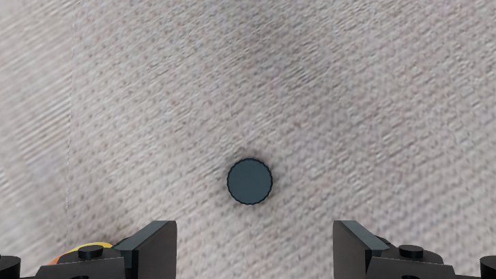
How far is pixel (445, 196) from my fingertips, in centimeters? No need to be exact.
19 centimetres
